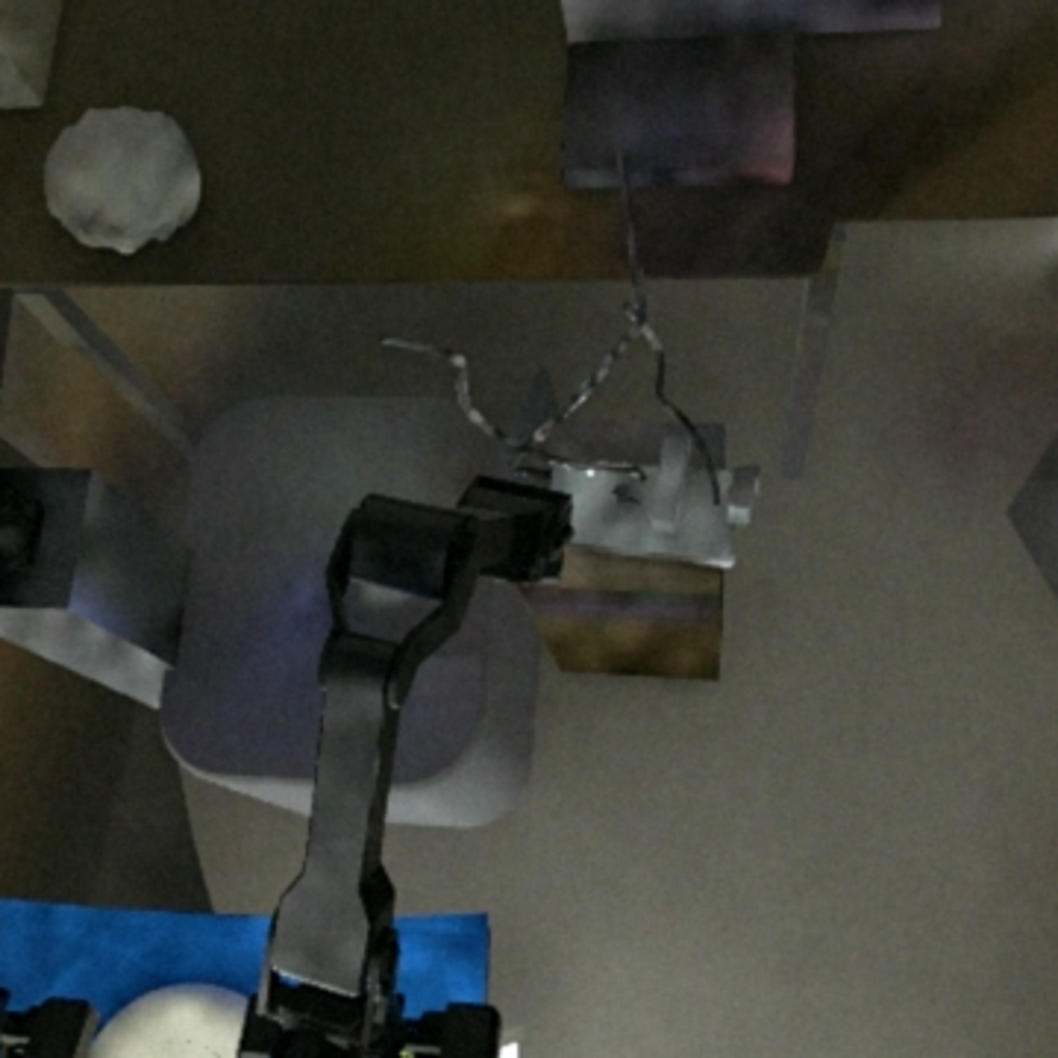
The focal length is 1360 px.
Relative to the camera, the dark case at (645, 86) sits at a depth of 1.35 meters.
At full length, the dark case at (645, 86) measures close to 0.22 meters.
The direct distance between the low carton at (645, 606) and the dark case at (645, 86) works out to 0.56 meters.
